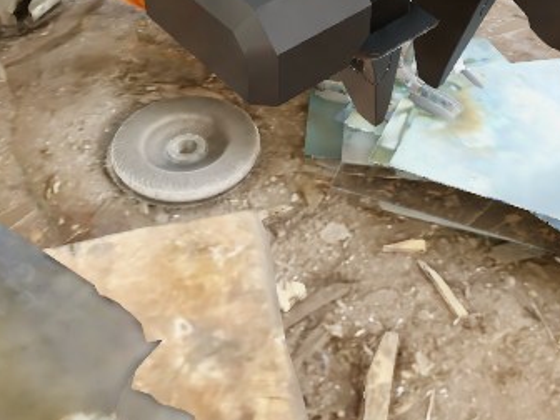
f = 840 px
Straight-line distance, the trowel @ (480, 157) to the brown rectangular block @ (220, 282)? 18.1 cm
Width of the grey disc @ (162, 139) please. 9.5 cm, roughly.
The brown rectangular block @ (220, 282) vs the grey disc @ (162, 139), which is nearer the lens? The brown rectangular block sits closer.
